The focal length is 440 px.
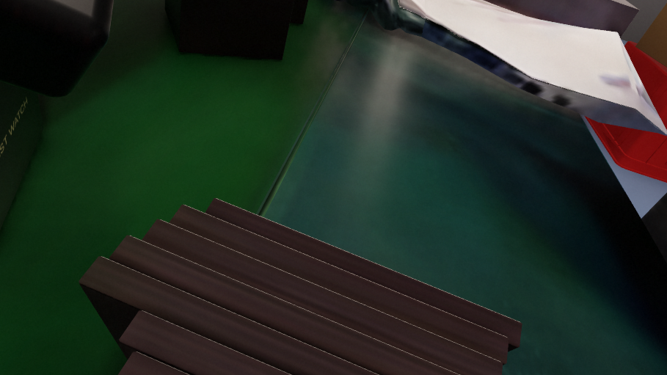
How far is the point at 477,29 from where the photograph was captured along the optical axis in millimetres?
539

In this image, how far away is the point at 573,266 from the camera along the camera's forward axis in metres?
0.287

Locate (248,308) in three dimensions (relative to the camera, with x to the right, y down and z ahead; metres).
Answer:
(-0.019, 0.027, 0.096)

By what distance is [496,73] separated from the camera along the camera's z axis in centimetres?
52.2

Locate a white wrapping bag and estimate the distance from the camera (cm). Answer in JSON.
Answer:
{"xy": [554, 59], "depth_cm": 53.0}

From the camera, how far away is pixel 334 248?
0.119 m

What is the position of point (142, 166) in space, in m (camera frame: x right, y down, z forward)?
(-0.110, -0.012, 0.251)

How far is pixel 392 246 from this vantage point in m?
0.254

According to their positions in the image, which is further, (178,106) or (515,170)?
(515,170)

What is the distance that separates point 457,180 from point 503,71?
0.245 metres

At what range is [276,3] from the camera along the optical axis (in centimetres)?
37.3

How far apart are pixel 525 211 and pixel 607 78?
0.299 m

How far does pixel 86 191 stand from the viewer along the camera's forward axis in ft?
0.738

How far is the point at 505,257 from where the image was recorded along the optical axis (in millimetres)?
275

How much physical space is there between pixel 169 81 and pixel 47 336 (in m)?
0.216

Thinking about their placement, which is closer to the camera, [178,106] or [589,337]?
[589,337]

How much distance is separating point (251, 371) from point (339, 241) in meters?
0.163

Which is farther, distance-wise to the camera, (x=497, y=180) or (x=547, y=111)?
(x=547, y=111)
